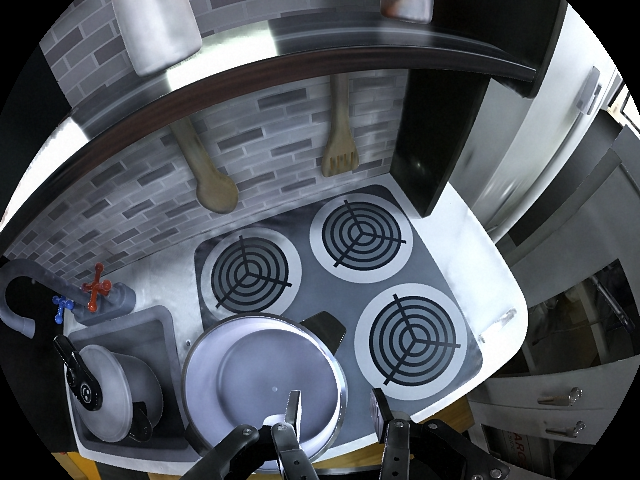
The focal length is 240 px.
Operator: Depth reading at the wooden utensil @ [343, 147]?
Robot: 23.4 cm
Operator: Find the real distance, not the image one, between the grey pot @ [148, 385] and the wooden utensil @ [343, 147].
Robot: 37.5 cm
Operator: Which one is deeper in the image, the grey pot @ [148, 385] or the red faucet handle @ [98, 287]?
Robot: the grey pot
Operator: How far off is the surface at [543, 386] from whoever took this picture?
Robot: 32.2 cm
